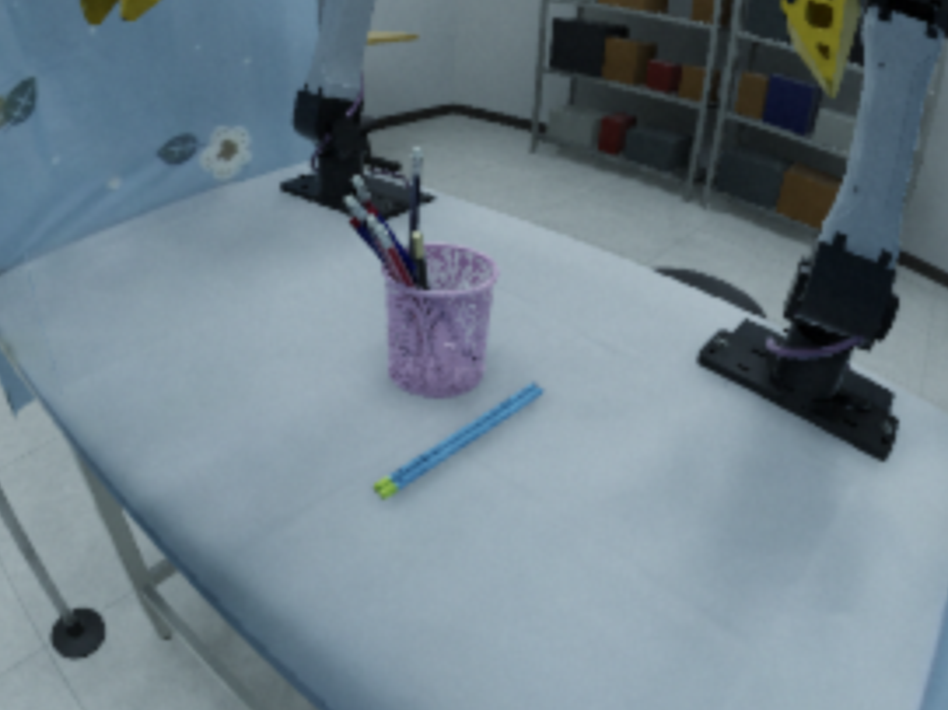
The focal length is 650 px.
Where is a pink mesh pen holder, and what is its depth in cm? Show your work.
Location: (435, 382)
Edges: (440, 241), (440, 398)
Span in the image = 398 − 241 = 157 px
Real span ≈ 12.8 cm
Distance = focal length × real span / span in the image = 650 × 12.8 / 157 = 53.0 cm
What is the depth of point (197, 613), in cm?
119.1
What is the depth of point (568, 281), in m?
0.667
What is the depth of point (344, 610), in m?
0.355
